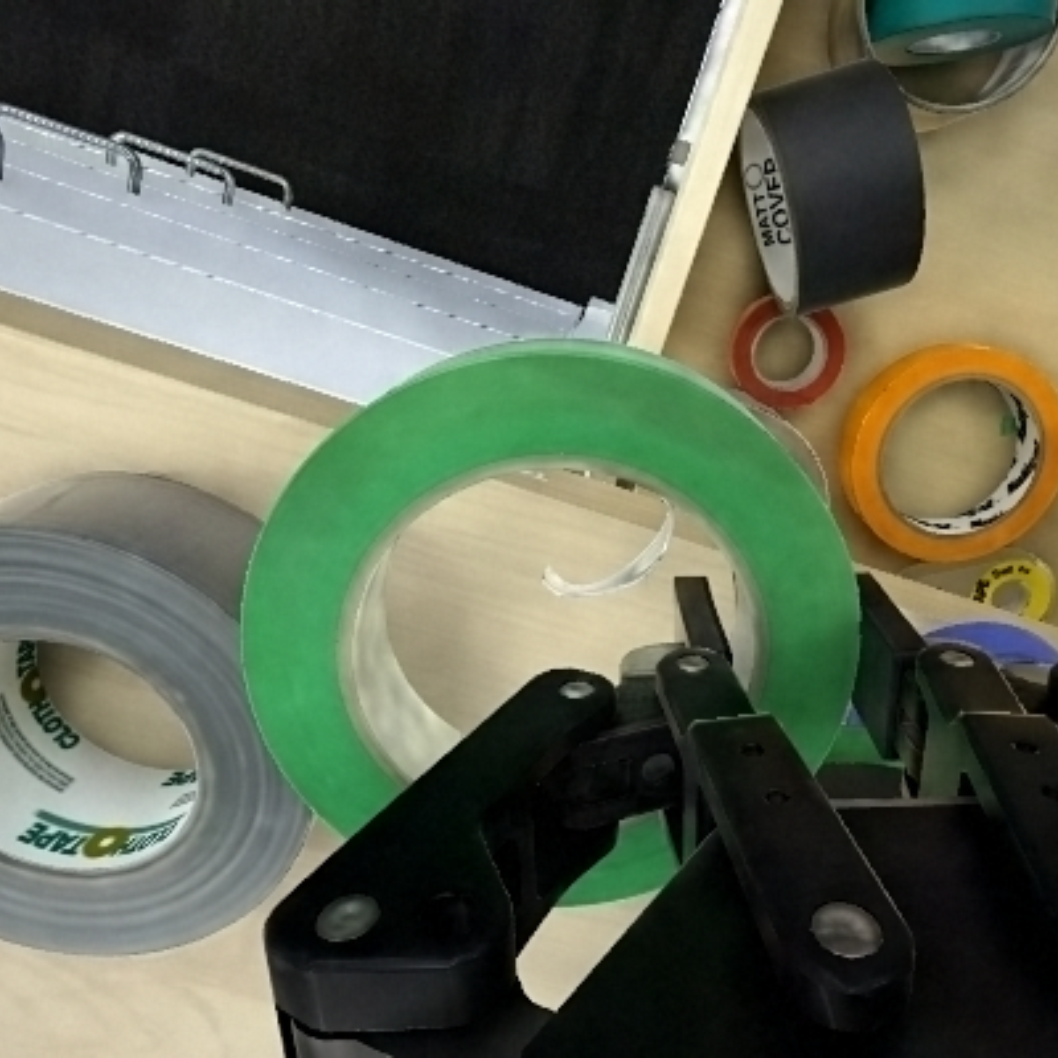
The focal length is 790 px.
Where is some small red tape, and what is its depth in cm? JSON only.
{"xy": [802, 395], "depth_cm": 37.4}
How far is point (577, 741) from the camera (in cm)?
11.1
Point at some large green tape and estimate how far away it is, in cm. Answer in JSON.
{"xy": [329, 509], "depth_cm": 14.0}
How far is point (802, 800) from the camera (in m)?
0.085
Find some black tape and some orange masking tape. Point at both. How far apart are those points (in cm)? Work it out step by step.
Black tape: pixel (839, 149), depth: about 27.9 cm
Orange masking tape: pixel (935, 366), depth: about 36.6 cm
Gap in the image plane: about 8.8 cm
Depth gap = 36.6 - 27.9 = 8.7 cm
Straight-line distance = sqrt(gap in the image plane^2 + depth gap^2) = sqrt(8.8^2 + 8.7^2) = 12.4 cm
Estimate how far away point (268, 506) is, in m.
0.247
